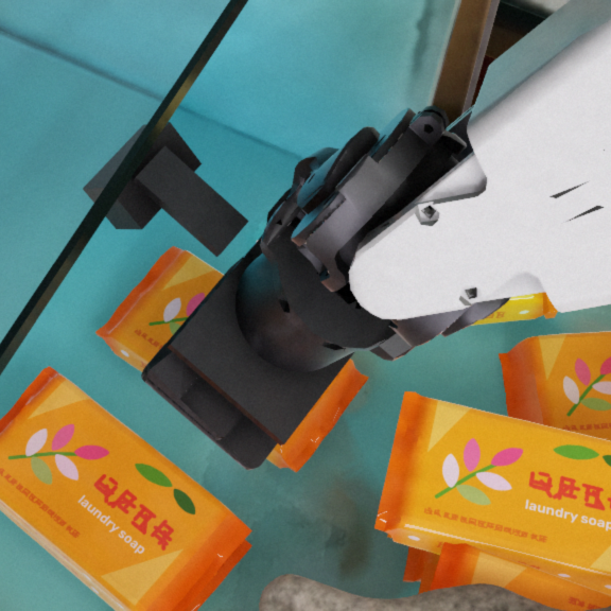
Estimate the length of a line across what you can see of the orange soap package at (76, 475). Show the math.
Real size ≈ 12.7 cm
Endpoints: (5, 415), (206, 585)
Size in pixels = √((206 − 5)² + (585 − 415)²) = 263 px
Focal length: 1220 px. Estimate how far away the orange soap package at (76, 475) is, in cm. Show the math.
Distance = focal length × real size ÷ size in pixels = 1220 × 12.7 ÷ 263 = 58.9 cm
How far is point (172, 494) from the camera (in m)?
0.557
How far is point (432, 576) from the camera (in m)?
0.558
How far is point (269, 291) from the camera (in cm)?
48.8
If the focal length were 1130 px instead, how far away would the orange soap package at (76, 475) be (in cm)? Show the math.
Distance = focal length × real size ÷ size in pixels = 1130 × 12.7 ÷ 263 = 54.6 cm
